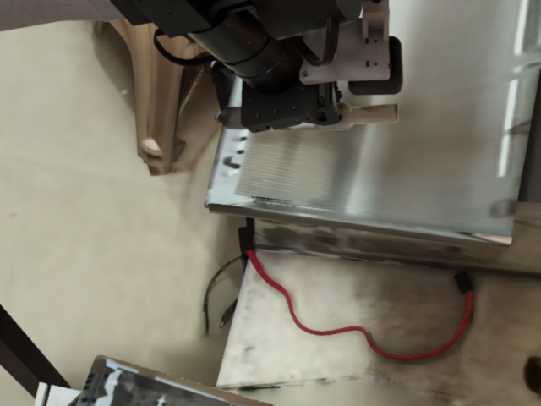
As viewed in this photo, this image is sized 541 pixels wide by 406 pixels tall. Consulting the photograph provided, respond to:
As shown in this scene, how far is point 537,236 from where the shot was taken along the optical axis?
100.1cm

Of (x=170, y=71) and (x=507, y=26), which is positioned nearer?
(x=507, y=26)

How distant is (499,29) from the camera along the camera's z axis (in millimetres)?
995

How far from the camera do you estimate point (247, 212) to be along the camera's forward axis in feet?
3.012

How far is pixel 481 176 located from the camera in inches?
36.61

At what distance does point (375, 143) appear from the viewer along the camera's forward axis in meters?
0.949

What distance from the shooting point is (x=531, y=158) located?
954mm

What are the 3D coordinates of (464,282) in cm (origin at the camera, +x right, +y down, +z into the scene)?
(20.3, 8.3, 108.0)

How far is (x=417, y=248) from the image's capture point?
41.66 inches

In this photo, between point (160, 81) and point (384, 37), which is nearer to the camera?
point (384, 37)

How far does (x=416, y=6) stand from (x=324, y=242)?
25.6cm

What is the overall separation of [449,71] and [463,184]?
11.9cm

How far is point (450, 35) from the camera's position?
995mm

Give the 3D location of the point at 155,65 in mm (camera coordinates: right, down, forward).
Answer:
(-191, -229, 1721)

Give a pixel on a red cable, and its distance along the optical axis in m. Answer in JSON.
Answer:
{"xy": [463, 286], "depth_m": 1.078}

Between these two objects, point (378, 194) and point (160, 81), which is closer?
point (378, 194)

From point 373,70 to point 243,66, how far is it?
98 mm

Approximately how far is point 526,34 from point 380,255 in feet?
0.885
